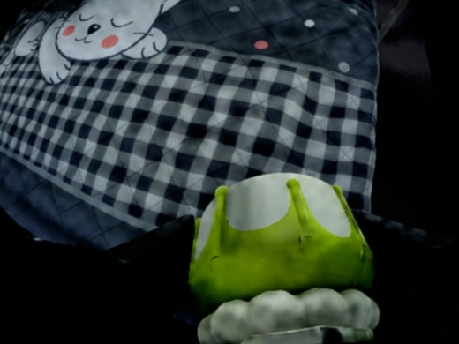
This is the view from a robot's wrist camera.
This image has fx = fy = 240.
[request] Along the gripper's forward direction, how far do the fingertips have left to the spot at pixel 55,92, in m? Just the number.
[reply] 0.064
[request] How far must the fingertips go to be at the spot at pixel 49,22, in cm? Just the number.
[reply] 33.9
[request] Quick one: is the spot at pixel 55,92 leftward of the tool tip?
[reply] yes
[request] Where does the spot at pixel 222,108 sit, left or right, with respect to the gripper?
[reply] left
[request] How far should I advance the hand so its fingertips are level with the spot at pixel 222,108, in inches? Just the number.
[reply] 1.8
